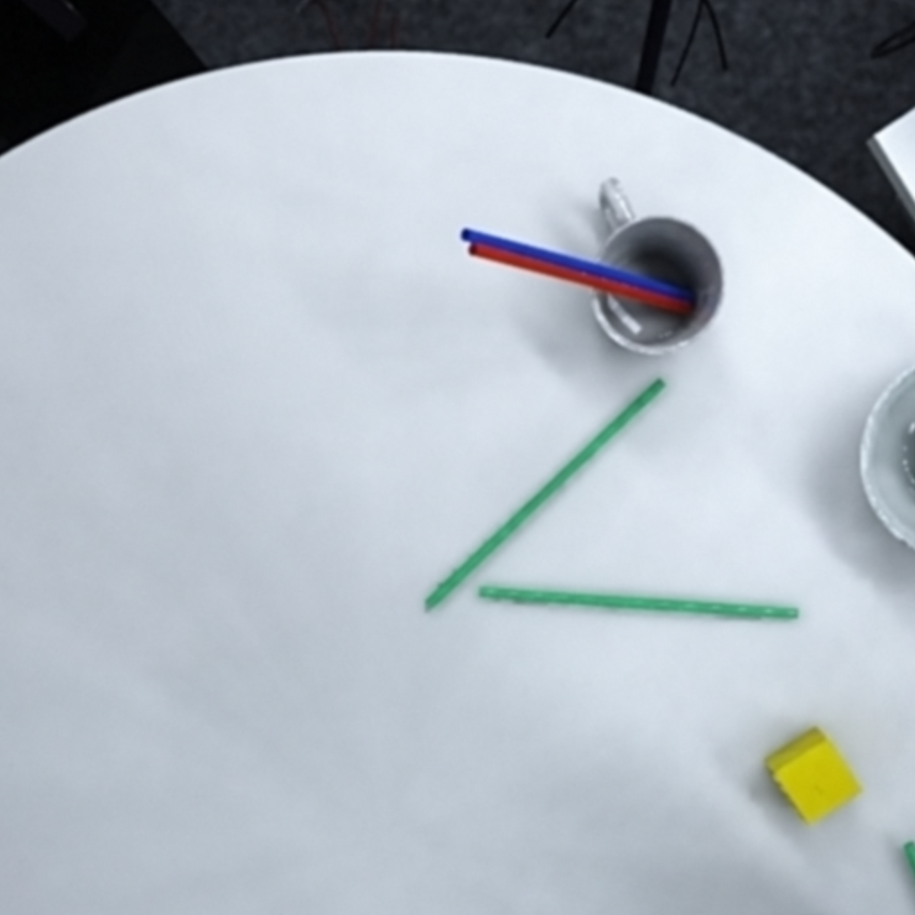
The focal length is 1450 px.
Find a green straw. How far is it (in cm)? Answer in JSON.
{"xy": [621, 422], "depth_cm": 109.5}
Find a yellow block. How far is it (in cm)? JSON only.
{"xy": [822, 781], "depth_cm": 108.0}
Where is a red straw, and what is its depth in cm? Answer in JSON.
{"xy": [474, 246], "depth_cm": 89.6}
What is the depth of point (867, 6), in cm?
176.6
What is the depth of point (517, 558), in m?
1.116
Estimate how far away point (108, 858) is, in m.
1.150
